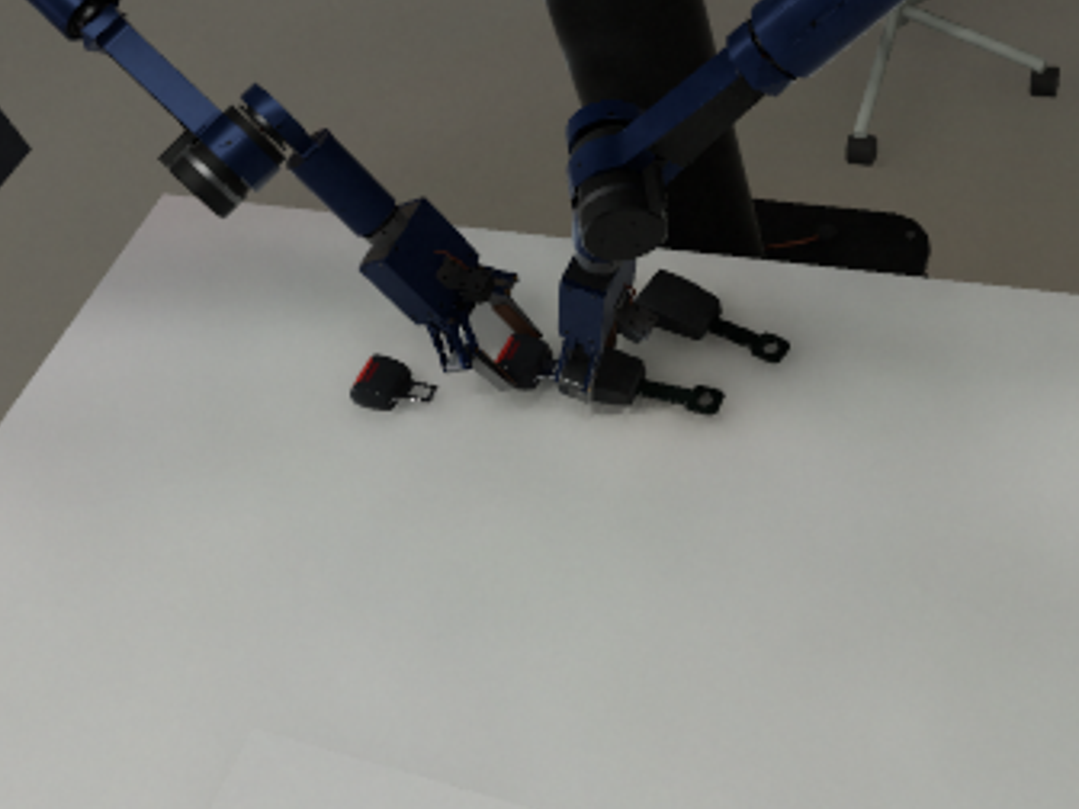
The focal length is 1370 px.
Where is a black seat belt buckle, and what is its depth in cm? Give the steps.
Location: (663, 293)
Edge pixels: (644, 289), (783, 358)
Span in the image = √((783 − 644)² + (358 − 289)²) = 155 px
True span ≈ 15.6 cm
Distance from the camera = focal length × true span / span in the image = 1370 × 15.6 / 155 = 137.9 cm
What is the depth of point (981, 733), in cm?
101.8
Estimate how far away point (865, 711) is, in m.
1.049
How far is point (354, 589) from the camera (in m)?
1.230
